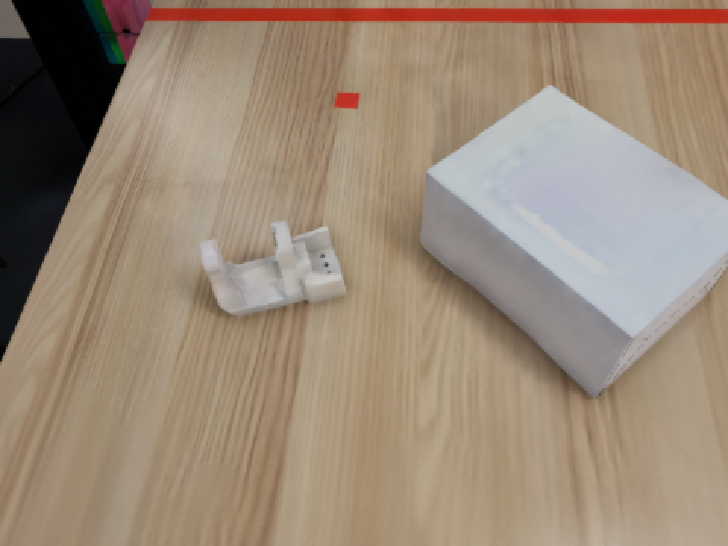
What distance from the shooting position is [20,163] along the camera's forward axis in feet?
2.84

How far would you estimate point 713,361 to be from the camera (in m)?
0.43

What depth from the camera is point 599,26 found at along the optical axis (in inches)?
24.08

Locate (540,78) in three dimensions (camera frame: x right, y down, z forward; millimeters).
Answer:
(147, -162, 578)

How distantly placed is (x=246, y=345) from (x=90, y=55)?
0.40m

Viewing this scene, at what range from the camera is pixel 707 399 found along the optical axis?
0.41 meters

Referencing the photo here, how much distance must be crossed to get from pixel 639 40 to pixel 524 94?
0.401 ft

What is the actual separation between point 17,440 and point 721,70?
0.59 m

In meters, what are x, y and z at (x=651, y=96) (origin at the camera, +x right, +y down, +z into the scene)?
(0.230, -0.142, 0.560)

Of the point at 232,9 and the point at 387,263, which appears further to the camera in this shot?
the point at 232,9

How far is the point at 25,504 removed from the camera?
395mm

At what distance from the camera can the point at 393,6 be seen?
643 millimetres

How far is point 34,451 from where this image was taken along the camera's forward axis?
413 millimetres

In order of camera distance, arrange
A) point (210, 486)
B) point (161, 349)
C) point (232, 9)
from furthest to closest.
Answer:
point (232, 9) → point (161, 349) → point (210, 486)

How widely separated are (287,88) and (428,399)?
12.05 inches

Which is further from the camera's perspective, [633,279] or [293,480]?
[293,480]

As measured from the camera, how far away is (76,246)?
19.71 inches
